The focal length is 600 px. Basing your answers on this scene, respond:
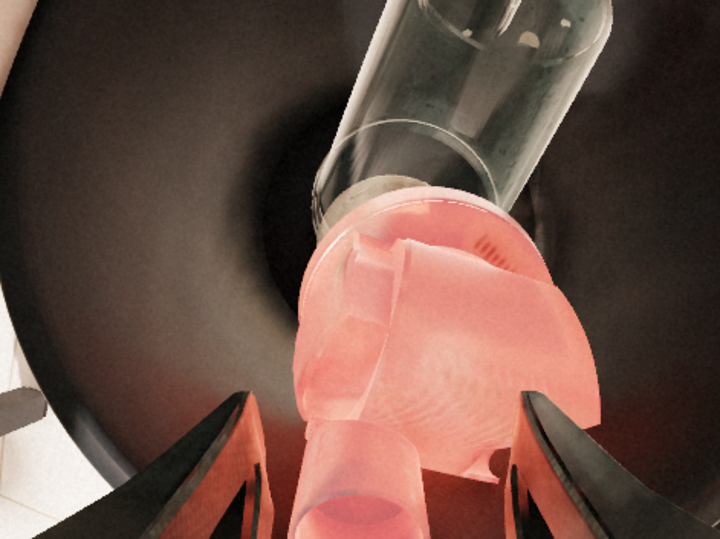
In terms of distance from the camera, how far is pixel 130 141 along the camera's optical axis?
20.3 cm

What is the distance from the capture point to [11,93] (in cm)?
13.8

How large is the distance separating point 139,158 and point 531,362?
0.511 ft

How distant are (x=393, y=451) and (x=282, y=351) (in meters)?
0.162

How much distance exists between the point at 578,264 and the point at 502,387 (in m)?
0.185

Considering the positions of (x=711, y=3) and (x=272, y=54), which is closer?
(x=711, y=3)

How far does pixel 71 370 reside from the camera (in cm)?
14.0

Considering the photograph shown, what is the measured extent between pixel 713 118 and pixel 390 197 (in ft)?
0.437

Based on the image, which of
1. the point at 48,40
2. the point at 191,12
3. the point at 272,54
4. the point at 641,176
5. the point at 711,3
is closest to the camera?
the point at 48,40

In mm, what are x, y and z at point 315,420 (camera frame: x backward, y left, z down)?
(-198, 15, 51)

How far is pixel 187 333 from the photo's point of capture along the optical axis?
21.8cm

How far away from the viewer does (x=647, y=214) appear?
9.99 inches

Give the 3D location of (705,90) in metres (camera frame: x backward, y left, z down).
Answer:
(-0.200, -0.136, -0.069)

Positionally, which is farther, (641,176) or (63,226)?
(641,176)

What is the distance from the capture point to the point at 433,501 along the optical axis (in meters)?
0.188

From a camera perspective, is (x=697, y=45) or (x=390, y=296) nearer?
(x=390, y=296)

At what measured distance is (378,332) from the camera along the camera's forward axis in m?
0.154

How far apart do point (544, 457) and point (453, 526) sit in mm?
113

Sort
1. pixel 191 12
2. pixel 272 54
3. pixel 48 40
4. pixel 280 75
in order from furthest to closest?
pixel 280 75 → pixel 272 54 → pixel 191 12 → pixel 48 40

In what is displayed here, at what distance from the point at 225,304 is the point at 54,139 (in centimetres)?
13.2

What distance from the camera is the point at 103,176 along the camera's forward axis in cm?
18.6

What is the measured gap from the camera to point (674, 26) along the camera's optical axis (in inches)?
7.83

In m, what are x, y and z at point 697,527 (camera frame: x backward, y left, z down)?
(-0.050, -0.034, 0.028)
